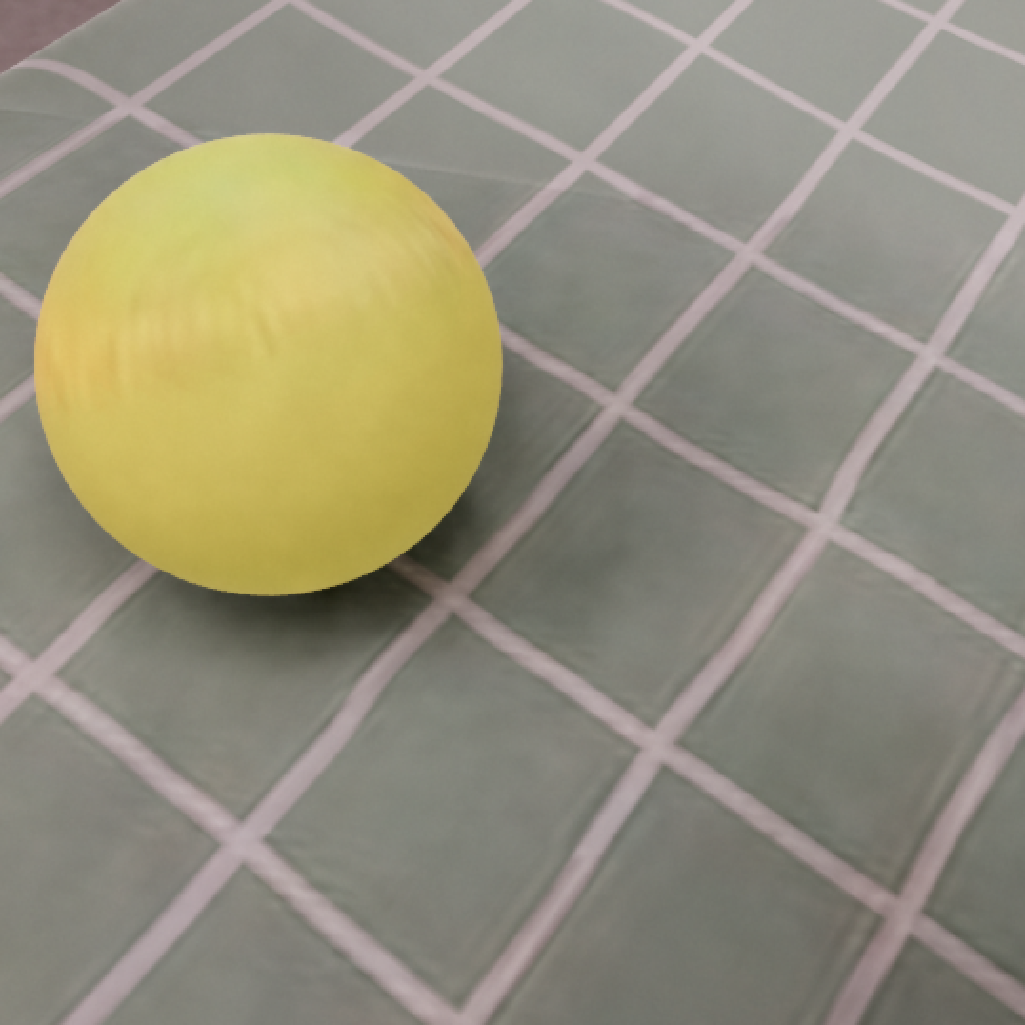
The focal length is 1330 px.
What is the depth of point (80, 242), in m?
0.17
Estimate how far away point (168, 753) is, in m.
0.18
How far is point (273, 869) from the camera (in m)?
0.17
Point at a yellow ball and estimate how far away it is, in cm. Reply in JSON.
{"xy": [227, 340], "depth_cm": 15.2}
